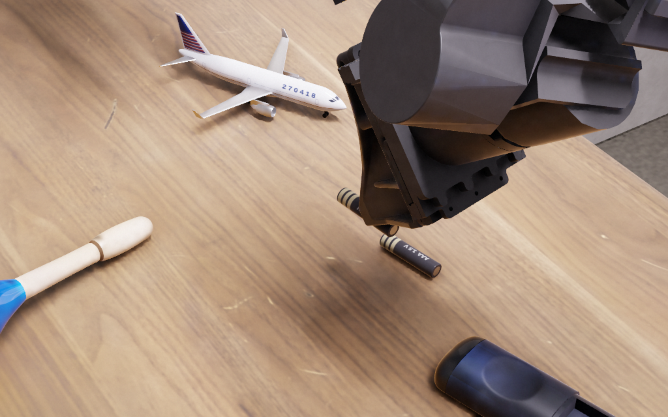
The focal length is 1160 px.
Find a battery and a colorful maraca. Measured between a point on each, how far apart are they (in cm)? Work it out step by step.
Battery: at (391, 244), depth ~ 73.7 cm
Colorful maraca: at (75, 261), depth ~ 70.7 cm
Difference in the image plane ~ 19.3 cm
Depth difference = 73.7 - 70.7 = 3.0 cm
Distance = sqrt(difference in the image plane**2 + depth difference**2) = sqrt(19.3**2 + 3.0**2) = 19.5 cm
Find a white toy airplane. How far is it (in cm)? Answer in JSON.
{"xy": [237, 73], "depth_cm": 86.6}
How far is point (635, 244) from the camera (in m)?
0.75
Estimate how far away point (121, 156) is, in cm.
82.0
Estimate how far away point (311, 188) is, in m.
0.79
